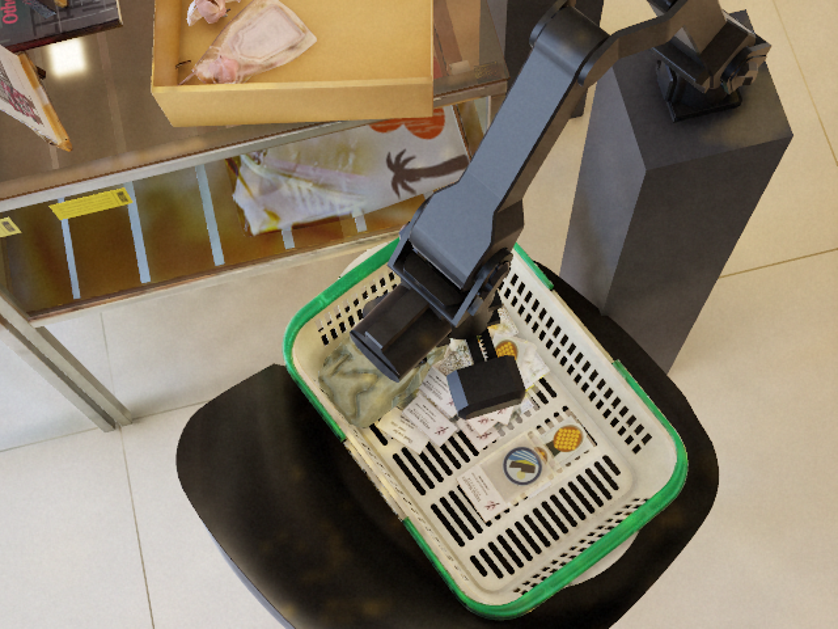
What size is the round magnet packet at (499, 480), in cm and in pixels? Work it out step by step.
True span ≈ 9.9 cm
Endpoints: (470, 500), (540, 453)
Apparent span = √((540 - 470)² + (500 - 453)²) = 84 px
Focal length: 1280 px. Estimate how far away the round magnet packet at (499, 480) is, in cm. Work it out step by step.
Depth = focal length × true span / apparent span = 1280 × 9.9 / 84 = 150.9 cm
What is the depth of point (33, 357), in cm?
164.4
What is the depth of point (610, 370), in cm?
141.5
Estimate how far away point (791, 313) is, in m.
1.970
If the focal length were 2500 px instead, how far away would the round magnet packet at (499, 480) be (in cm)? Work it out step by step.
Depth = focal length × true span / apparent span = 2500 × 9.9 / 84 = 294.6 cm
